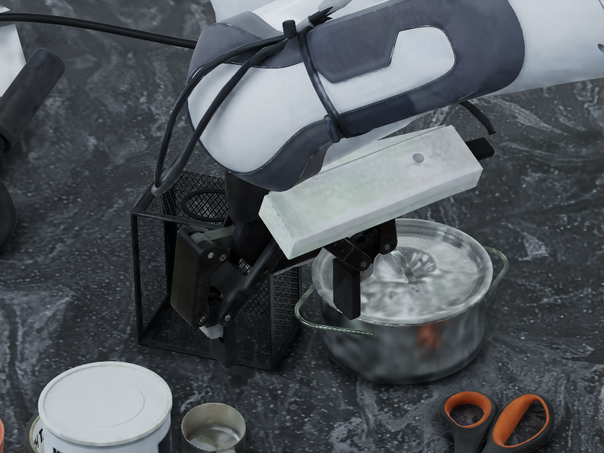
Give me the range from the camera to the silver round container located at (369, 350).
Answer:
That's 2.19m.
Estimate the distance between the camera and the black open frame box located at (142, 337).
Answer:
Depth: 2.25m.
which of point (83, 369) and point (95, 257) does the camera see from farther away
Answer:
Point (95, 257) is the more distant one.
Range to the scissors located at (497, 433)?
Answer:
The scissors located at (497, 433) sit about 2.14m away.
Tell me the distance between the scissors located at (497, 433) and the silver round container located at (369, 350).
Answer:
Around 0.11m.
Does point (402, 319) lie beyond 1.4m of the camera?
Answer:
yes
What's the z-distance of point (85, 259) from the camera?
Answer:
Roughly 2.33m.
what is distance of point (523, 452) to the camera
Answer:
2.13m from the camera.
